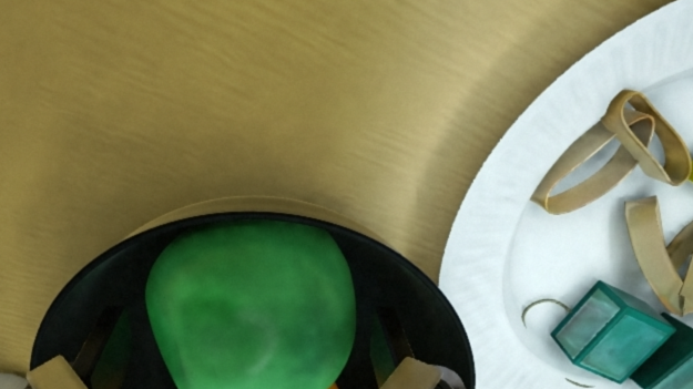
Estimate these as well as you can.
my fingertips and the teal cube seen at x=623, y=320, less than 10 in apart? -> Yep
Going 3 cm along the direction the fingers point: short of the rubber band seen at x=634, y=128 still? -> Yep
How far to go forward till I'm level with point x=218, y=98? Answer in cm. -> 5.4 cm more.
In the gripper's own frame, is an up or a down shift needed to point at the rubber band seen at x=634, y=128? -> It's up in the gripper's frame.
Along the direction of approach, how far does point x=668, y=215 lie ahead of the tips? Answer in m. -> 0.056 m along the approach axis.
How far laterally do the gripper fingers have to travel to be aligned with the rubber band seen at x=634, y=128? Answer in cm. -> Something like 15.5 cm right.
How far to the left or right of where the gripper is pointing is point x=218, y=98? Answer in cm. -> 1.5 cm left to line up with point x=218, y=98.
